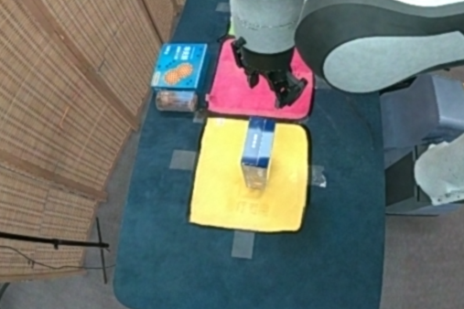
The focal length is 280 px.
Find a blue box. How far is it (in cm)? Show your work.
Location: (253, 159)
Edges: (242, 150), (271, 155)
Size in the image = √((271 - 242)² + (155 - 150)²) = 29 px
True size ≈ 5.5 cm
Distance from the camera = focal length · true size / size in the image = 280 · 5.5 / 29 = 53.1 cm
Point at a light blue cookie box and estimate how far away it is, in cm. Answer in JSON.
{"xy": [183, 58], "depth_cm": 77.5}
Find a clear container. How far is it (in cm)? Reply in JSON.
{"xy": [188, 105], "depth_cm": 72.6}
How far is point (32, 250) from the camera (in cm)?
80.9
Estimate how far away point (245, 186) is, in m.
0.703
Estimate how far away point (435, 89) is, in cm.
79.9
